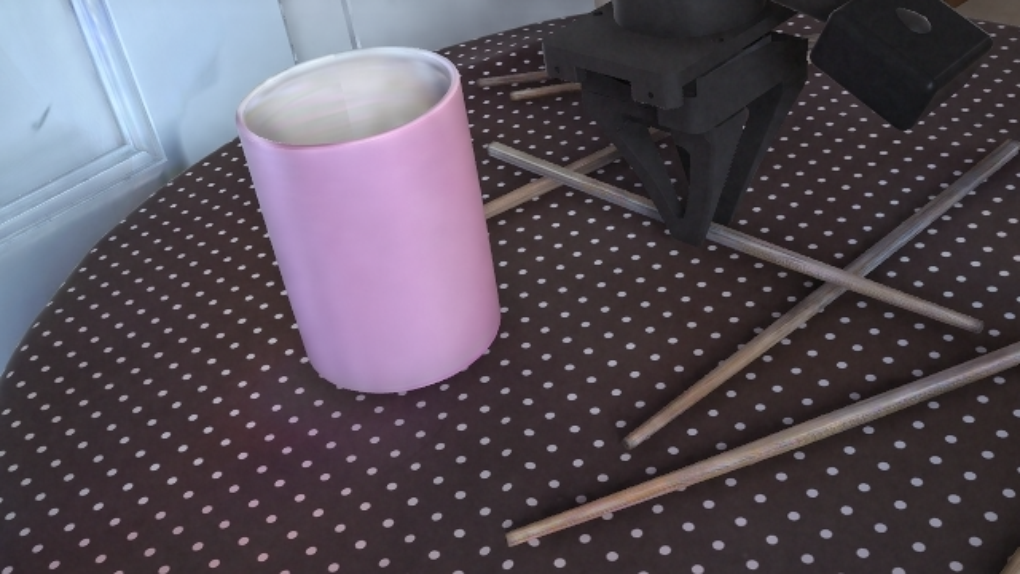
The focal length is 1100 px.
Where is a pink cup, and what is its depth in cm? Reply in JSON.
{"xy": [384, 209], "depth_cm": 38.0}
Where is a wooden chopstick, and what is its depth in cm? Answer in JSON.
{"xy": [963, 372], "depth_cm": 38.1}
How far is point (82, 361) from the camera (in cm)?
47.2
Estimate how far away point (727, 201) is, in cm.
46.6
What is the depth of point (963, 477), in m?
0.350
